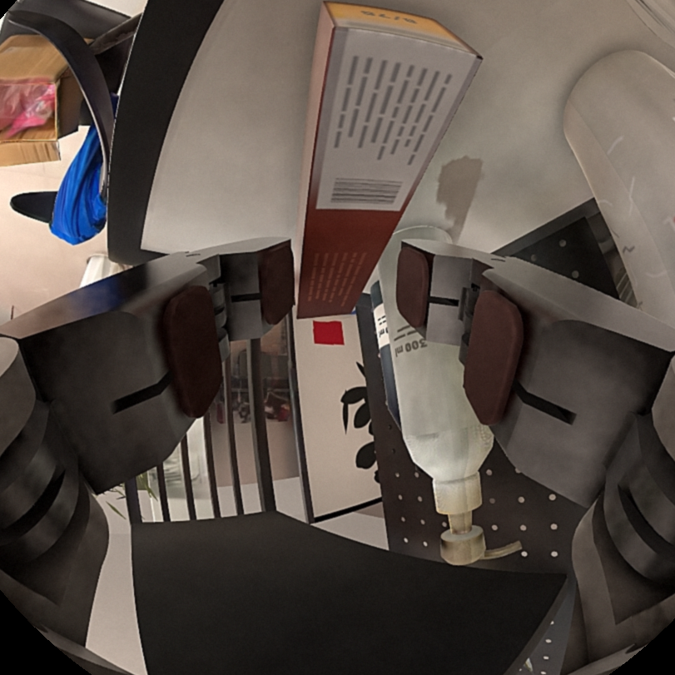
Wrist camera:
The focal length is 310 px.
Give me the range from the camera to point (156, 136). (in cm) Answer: Point (156, 136) sits about 9.8cm away.
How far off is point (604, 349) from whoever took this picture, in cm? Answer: Its depth is about 3.7cm.
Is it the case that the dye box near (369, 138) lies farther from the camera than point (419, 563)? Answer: No.
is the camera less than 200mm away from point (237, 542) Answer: No.
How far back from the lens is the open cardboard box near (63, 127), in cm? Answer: The depth is 33.6cm.
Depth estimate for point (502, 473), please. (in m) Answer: 0.235m.
